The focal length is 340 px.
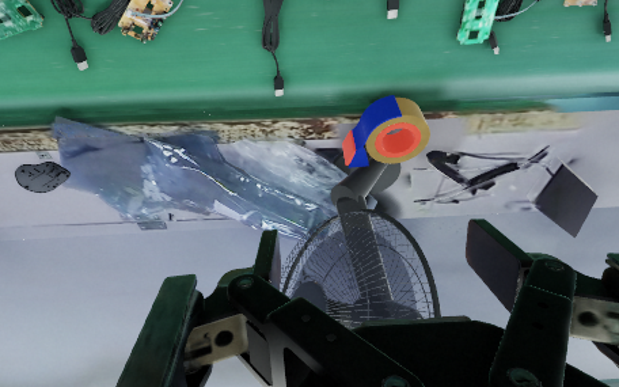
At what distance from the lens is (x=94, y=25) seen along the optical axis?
440 millimetres

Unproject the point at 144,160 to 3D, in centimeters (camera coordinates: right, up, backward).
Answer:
(-30.8, 6.6, -62.8)

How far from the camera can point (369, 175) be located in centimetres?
58.7

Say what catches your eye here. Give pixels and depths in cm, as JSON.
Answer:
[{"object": "plastic bag", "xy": [162, 164], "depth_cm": 63.7}, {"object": "dark grey fan", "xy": [378, 283], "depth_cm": 47.4}, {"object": "tan circuit board", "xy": [158, 10], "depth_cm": 43.4}, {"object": "green circuit board", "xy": [482, 22], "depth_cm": 45.9}]

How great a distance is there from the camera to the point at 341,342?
81 millimetres

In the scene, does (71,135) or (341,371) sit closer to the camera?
(341,371)

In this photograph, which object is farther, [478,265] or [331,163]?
[331,163]

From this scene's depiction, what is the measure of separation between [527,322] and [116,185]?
2.455 feet

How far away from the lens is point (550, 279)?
0.106 metres

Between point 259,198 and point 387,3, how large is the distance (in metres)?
0.421

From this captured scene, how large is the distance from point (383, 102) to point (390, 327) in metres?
0.495

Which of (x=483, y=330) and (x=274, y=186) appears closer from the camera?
(x=483, y=330)

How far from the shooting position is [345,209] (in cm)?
55.3

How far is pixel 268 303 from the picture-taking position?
0.331 ft

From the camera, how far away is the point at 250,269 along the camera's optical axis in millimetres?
127

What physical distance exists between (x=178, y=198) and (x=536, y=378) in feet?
2.396

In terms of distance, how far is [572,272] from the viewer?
109 mm

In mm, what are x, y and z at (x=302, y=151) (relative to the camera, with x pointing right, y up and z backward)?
(-16, 84, -625)
